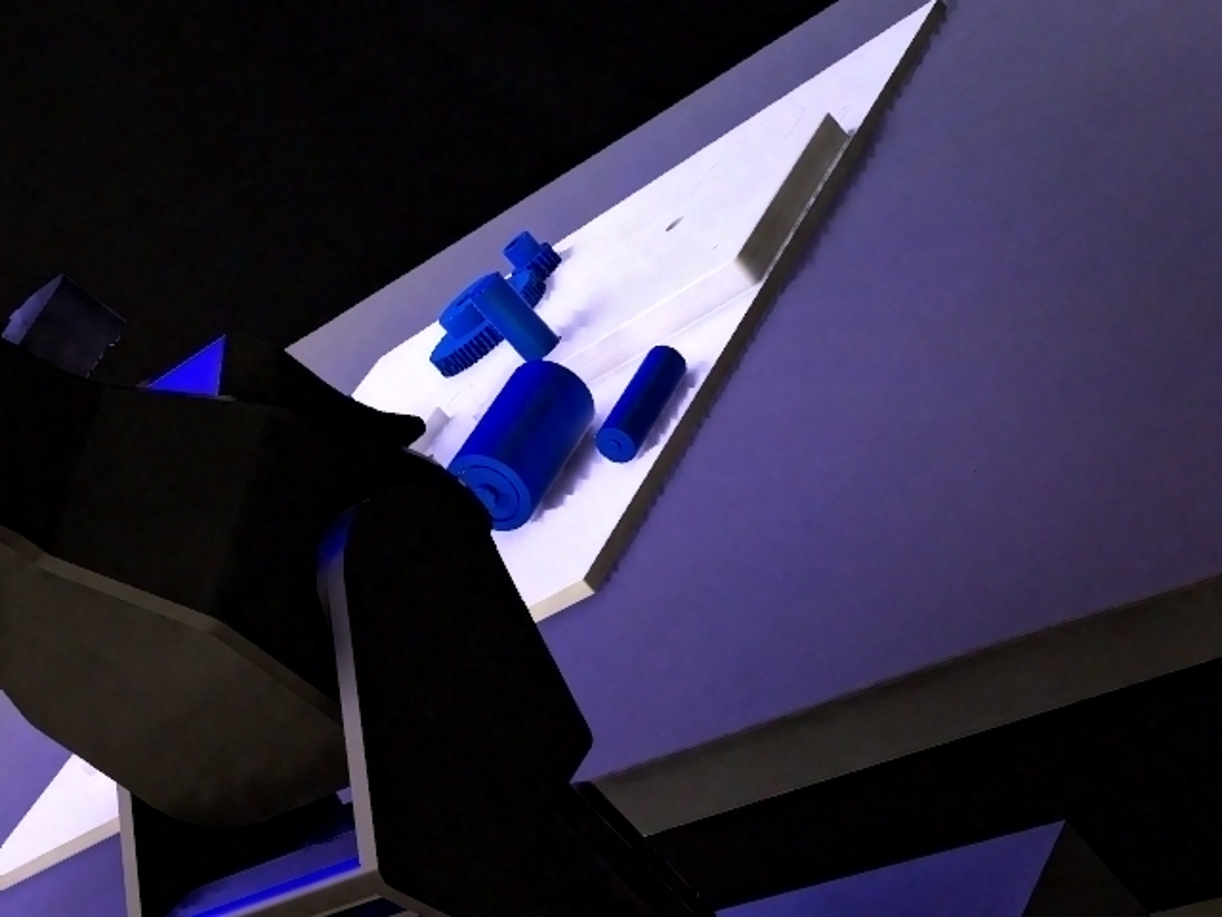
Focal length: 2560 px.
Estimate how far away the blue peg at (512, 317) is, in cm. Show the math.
True size: about 3.8 cm
Endpoints: (481, 282), (546, 355)
Size in pixels = sqrt((546 - 481)^2 + (355 - 282)^2) = 98 px
Distance = focal length * true size / size in pixels = 2560 * 3.8 / 98 = 99.3 cm
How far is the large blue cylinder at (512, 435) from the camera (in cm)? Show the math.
True size: about 3.3 cm
Endpoints: (483, 415), (561, 470)
Size in pixels = sqrt((561 - 483)^2 + (470 - 415)^2) = 95 px
Distance = focal length * true size / size in pixels = 2560 * 3.3 / 95 = 88.9 cm
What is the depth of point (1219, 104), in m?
0.733
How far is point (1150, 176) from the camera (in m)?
0.726
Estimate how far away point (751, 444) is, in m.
0.793
